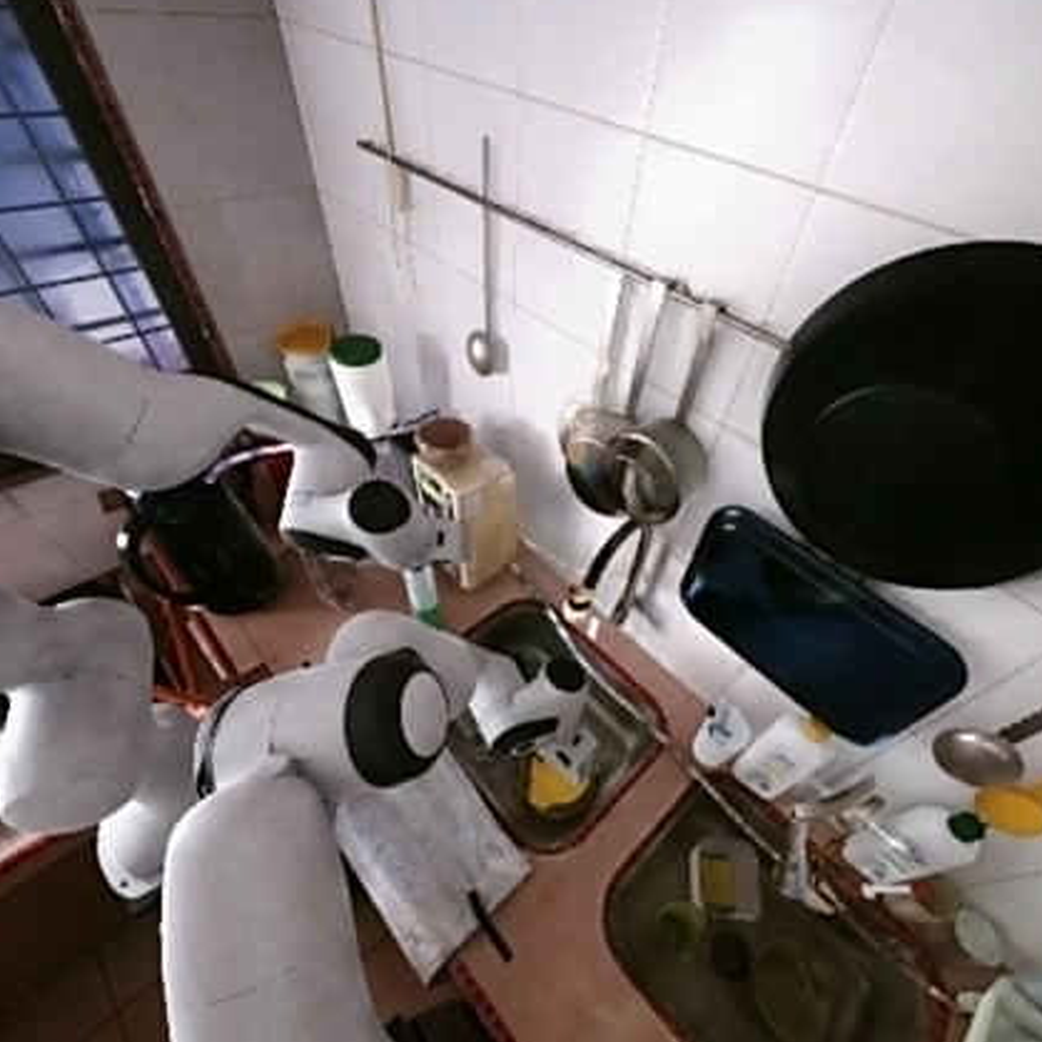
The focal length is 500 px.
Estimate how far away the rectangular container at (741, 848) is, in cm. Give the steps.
Actual size ≈ 13.7 cm
Edge pixels: (726, 837), (726, 916)
Apparent size = 916 − 837 = 79 px
Distance = focal length × actual size / apparent size = 500 × 13.7 / 79 = 86.7 cm
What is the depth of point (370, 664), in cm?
40.3
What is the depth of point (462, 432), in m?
0.928
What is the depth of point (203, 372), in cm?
49.6
